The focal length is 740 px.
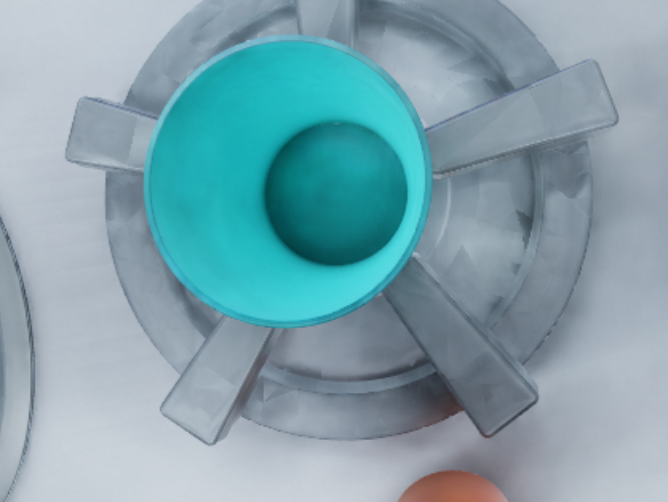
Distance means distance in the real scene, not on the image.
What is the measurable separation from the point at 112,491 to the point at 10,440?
3.7 centimetres

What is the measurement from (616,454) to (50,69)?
20.2 cm

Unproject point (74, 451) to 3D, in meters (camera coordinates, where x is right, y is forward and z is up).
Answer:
(-0.082, 0.215, -0.061)

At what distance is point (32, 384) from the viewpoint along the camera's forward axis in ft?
0.702

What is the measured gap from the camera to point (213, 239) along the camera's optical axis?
146 mm

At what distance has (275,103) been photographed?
15.6 centimetres

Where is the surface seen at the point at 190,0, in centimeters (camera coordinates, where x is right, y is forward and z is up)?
(-4.2, 20.4, 7.2)

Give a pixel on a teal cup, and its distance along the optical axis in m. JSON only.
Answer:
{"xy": [261, 139], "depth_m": 0.170}

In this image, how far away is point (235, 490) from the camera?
20.9cm

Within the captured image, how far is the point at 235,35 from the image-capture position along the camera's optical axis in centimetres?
19.4

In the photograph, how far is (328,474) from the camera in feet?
0.671

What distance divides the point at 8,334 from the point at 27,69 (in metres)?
0.081

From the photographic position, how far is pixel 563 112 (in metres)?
0.166

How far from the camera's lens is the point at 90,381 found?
0.213 meters

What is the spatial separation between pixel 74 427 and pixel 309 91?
13.0 cm
